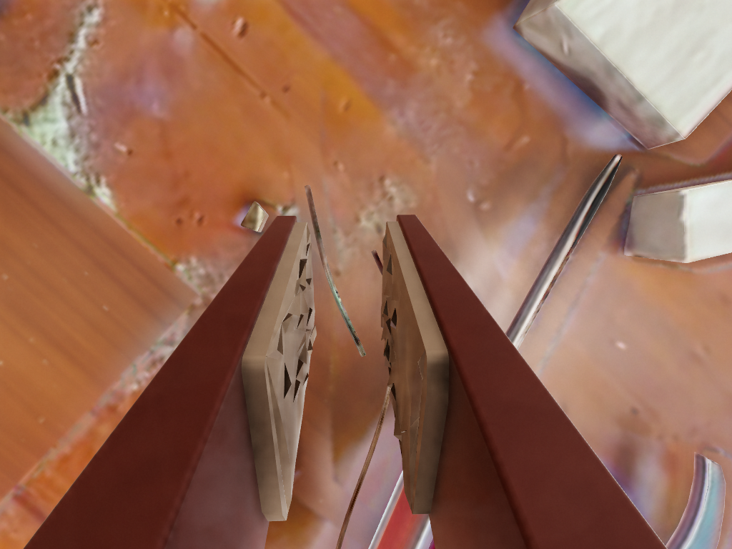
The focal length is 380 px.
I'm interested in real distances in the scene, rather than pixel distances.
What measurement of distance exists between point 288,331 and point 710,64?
0.117 meters

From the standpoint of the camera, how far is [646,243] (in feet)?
0.332

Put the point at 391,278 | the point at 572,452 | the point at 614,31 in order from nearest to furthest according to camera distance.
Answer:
the point at 572,452 → the point at 391,278 → the point at 614,31

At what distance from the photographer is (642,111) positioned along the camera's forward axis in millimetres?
94

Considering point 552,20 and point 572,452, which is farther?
point 552,20

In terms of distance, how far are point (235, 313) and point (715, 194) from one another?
119 millimetres

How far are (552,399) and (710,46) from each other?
0.113 m

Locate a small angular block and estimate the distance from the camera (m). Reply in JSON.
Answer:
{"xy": [256, 211], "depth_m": 0.097}

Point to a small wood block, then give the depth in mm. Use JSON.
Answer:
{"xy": [683, 211], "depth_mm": 96}

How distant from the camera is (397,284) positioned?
5.0cm

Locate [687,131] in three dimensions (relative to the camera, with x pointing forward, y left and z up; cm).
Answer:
(9.1, -7.7, 3.4)

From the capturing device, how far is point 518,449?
0.93 inches

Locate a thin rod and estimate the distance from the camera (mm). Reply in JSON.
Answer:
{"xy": [310, 206], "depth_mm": 99}

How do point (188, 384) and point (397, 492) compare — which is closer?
point (188, 384)

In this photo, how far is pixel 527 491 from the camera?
0.021 m

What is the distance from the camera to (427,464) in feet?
0.124

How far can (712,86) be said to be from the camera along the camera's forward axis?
9.1 centimetres

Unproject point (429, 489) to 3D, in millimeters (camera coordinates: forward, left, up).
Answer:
(40, -7, -23)

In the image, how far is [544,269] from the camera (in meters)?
0.093
